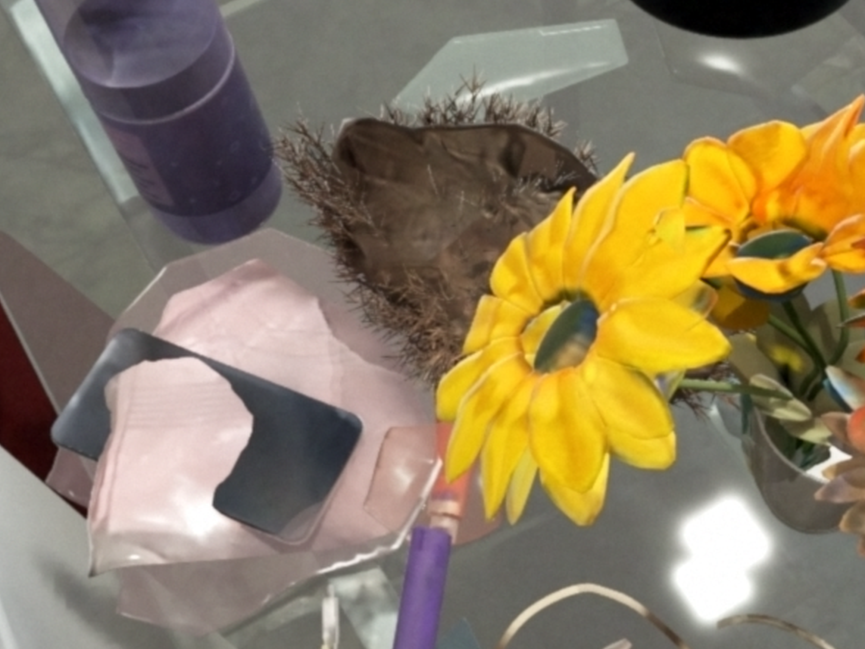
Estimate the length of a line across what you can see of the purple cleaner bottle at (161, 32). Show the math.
True span ≈ 7.4 cm
Edges: (72, 72), (218, 8)
Span in the image = √((218 − 72)² + (72 − 8)²) = 159 px
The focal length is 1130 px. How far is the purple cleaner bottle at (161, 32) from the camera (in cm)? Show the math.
Depth = focal length × true span ÷ span in the image = 1130 × 7.4 ÷ 159 = 52.6 cm
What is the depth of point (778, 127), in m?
0.415
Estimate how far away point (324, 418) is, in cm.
55.8
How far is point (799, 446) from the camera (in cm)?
52.3
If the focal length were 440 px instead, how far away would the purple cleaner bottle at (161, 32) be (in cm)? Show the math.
Depth = focal length × true span ÷ span in the image = 440 × 7.4 ÷ 159 = 20.5 cm
